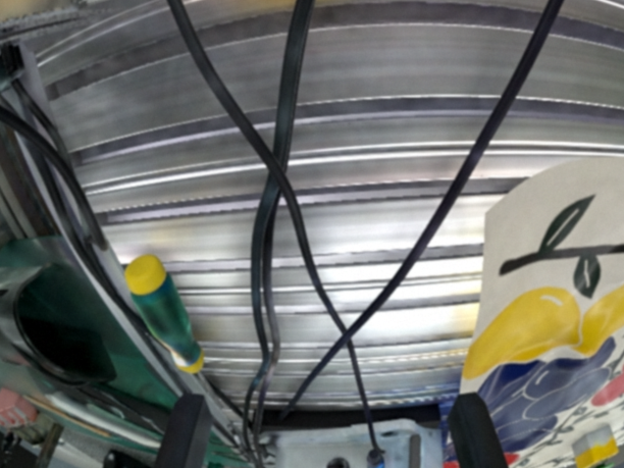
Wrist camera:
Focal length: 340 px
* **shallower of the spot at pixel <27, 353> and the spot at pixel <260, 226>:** the spot at pixel <260, 226>
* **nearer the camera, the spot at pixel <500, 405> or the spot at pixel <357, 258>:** the spot at pixel <357, 258>
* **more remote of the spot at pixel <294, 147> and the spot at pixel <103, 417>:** the spot at pixel <103, 417>
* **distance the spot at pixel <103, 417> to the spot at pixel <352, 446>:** 478mm
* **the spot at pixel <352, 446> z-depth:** 286mm
